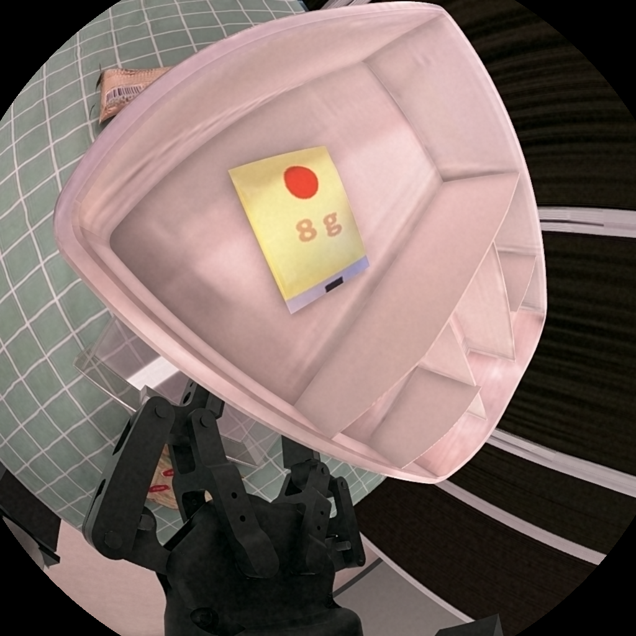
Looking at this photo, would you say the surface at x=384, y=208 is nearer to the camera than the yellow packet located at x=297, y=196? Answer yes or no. No
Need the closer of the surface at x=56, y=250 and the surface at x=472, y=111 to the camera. I'd say the surface at x=472, y=111.
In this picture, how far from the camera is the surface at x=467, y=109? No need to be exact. Around 8 centimeters.
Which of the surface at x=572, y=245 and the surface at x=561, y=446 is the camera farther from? My answer is the surface at x=561, y=446.
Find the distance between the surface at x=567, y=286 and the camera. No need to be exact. The camera is 30 centimeters from the surface at x=567, y=286.
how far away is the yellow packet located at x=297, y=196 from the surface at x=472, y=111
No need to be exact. Around 10 centimeters.
